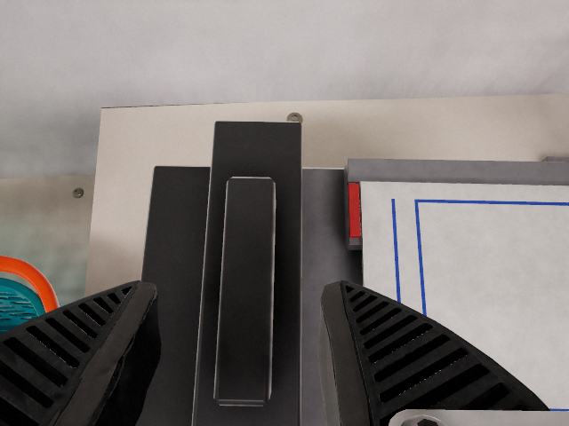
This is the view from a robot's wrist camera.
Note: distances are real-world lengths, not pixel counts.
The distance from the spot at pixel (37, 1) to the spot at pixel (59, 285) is 316 millimetres.
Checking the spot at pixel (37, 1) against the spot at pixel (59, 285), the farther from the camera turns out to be the spot at pixel (59, 285).
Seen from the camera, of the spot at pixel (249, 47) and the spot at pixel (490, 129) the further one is the spot at pixel (490, 129).
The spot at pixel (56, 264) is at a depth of 482 millimetres.
